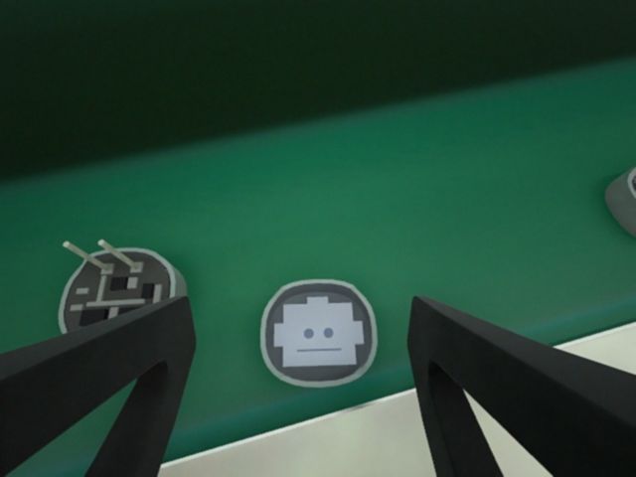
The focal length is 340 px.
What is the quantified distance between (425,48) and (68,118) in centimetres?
14.4

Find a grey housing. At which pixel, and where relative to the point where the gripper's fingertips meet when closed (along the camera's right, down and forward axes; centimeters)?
[335,347], offset (0.8, 0.8, 0.6)

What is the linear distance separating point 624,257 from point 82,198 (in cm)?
17.2

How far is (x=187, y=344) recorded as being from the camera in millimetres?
76

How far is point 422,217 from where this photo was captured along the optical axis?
0.109 meters

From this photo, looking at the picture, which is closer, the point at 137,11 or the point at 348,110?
the point at 348,110

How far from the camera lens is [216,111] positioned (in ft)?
0.417

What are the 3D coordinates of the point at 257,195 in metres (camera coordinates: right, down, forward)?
(-0.020, -0.014, 0.112)

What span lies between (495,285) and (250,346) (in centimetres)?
7.2

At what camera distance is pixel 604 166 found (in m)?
0.118

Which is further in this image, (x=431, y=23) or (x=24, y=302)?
(x=431, y=23)

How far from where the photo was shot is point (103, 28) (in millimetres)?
147

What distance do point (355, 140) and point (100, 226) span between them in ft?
0.292

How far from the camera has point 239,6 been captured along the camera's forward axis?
0.154m

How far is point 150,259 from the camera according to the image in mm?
91

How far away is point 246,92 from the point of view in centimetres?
13.1

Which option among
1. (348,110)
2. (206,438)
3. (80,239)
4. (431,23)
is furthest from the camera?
(431,23)

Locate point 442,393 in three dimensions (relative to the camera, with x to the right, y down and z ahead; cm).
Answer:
(2.4, 2.9, 6.4)
